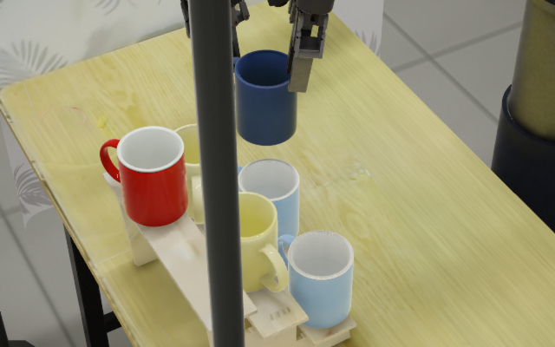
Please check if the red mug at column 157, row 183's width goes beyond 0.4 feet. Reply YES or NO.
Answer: NO
